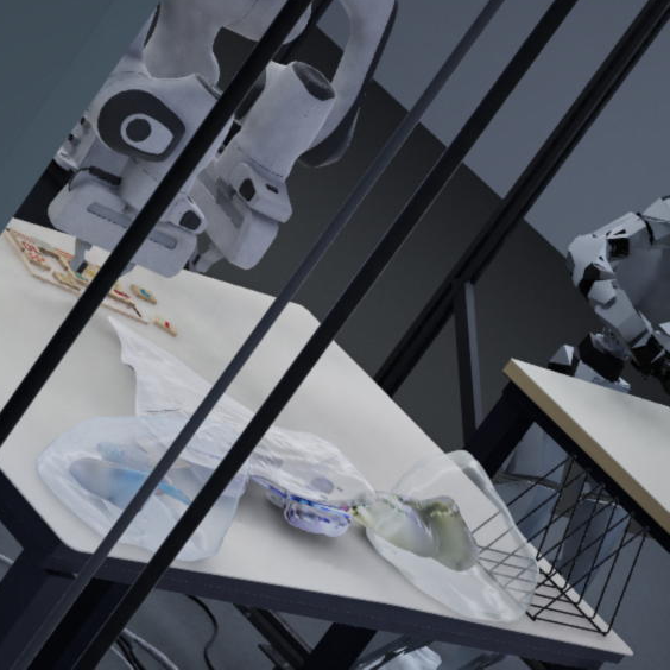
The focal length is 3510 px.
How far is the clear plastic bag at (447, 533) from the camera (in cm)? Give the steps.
Physical span ≈ 22.9 cm
Endpoints: (405, 473), (508, 622)
Span in the image = √((508 - 405)² + (622 - 473)²) = 181 px
Depth = focal length × physical span / span in the image = 3510 × 22.9 / 181 = 444.1 cm
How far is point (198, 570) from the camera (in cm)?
392.2
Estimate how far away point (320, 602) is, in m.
4.141
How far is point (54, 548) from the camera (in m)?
3.760
